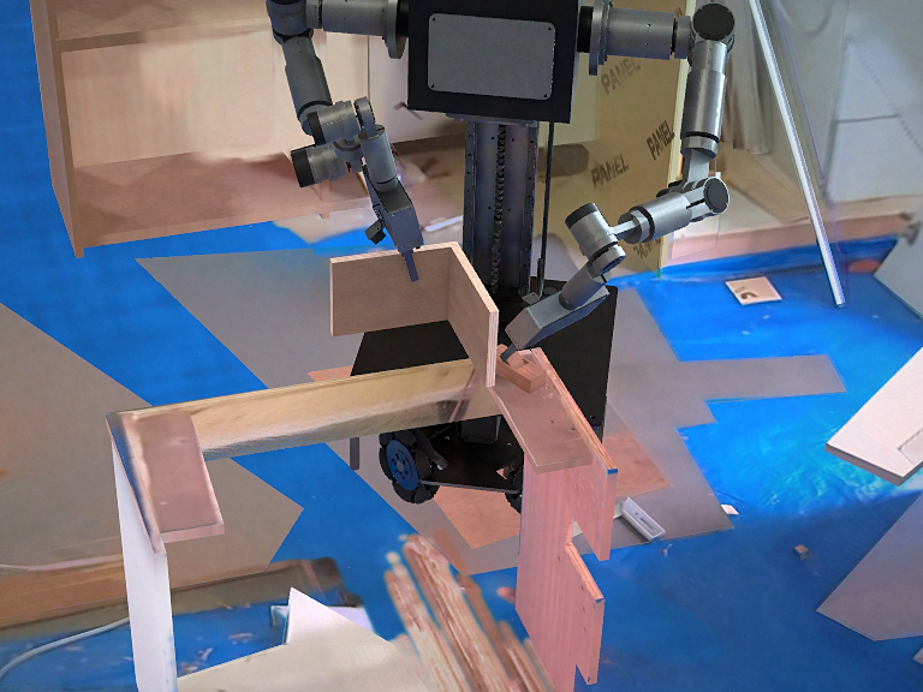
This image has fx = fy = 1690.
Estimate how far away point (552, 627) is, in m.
3.051
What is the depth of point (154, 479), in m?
2.598
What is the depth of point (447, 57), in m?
2.901
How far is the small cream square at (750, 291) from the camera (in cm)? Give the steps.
Real size: about 11.7 cm
Edge pixels: (730, 293), (776, 289)
Apparent size = sqrt((776 - 730)^2 + (293 - 289)^2) = 46 px
Distance = focal length * real size / apparent size = 1690 * 11.7 / 46 = 429.8 cm
